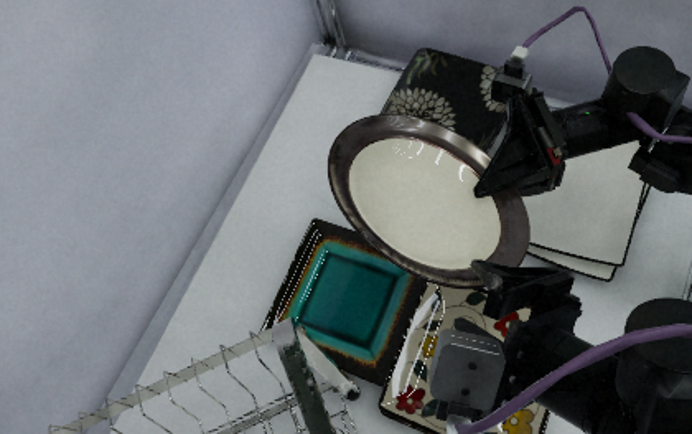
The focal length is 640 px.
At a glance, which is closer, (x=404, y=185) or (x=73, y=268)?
(x=404, y=185)

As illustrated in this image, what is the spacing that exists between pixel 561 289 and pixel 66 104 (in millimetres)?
575

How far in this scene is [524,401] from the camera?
347 mm

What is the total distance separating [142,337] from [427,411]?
1.553ft

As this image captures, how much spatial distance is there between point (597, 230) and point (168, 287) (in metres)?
0.68

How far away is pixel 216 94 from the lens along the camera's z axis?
1.00 metres

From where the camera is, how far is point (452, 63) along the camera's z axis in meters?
1.11

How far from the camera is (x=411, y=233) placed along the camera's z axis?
64.0 centimetres

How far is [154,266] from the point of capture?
3.278 ft

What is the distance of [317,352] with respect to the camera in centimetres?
67.8

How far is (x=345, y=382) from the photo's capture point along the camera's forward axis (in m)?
0.84

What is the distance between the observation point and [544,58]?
1078 millimetres

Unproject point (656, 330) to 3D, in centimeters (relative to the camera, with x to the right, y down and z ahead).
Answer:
(15.7, 5.7, 32.9)

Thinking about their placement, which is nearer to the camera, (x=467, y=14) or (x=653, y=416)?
(x=653, y=416)

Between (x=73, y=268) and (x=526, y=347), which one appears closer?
(x=526, y=347)

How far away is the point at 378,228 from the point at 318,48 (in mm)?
687

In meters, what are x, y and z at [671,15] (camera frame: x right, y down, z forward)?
(0.449, -0.278, 0.891)
